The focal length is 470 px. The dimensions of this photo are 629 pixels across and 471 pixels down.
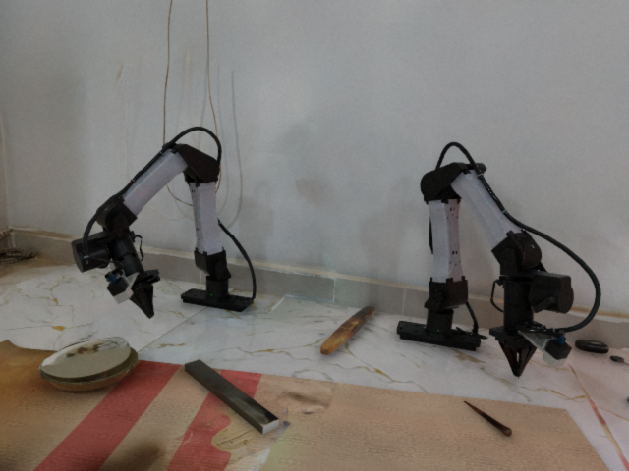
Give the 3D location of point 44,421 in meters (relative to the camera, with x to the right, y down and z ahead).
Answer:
(-0.436, 0.301, 0.753)

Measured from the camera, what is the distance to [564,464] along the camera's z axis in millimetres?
725

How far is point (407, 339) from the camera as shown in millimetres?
1153

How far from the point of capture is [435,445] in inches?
29.58

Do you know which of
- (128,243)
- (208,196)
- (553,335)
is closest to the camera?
(553,335)

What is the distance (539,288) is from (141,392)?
0.777 m

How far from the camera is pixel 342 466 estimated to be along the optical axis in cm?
69.1

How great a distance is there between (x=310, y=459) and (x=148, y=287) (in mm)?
601

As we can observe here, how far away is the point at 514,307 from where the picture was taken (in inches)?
37.30

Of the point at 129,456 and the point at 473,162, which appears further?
the point at 473,162

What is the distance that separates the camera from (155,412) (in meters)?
0.795

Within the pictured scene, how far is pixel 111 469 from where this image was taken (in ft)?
2.156

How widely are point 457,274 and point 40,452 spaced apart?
877mm

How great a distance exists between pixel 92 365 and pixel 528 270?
2.840ft

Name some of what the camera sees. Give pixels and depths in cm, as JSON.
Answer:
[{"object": "small dark case", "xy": [601, 347], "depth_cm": 113.4}, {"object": "brown wooden handle", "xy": [353, 327], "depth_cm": 115.1}, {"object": "shallow round dish", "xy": [85, 361], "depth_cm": 85.7}, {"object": "dark bar", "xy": [257, 421], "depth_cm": 76.3}]

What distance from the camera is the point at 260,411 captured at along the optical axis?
0.791 metres

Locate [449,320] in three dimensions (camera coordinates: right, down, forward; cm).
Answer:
(32.7, 20.6, 112.7)

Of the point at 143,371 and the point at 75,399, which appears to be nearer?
the point at 75,399
